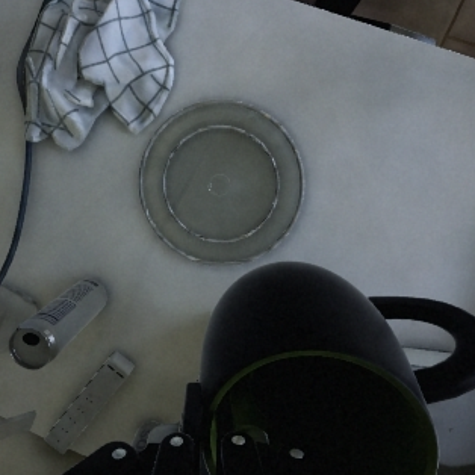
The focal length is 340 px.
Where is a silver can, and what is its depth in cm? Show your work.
Position in the image: (58, 325)
Edges: (16, 362), (98, 281)
Apparent span = √((98 − 16)² + (362 − 281)²) = 115 px
Physical span ≈ 15.4 cm
Depth = focal length × physical span / apparent span = 340 × 15.4 / 115 = 45.5 cm
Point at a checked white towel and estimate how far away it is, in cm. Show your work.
Position in the image: (105, 32)
Edges: (34, 30), (166, 48)
Apparent span = √((166 − 34)² + (48 − 30)²) = 133 px
Physical span ≈ 17.3 cm
Depth = focal length × physical span / apparent span = 340 × 17.3 / 133 = 44.2 cm
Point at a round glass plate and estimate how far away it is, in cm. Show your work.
Position in the image: (194, 198)
Edges: (221, 99), (221, 265)
Apparent span = 265 − 99 = 166 px
Physical span ≈ 23.2 cm
Depth = focal length × physical span / apparent span = 340 × 23.2 / 166 = 47.5 cm
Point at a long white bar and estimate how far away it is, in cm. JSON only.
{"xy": [112, 368], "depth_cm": 53.4}
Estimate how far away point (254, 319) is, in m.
0.149
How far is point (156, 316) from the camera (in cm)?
54.1
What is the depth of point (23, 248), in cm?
55.6
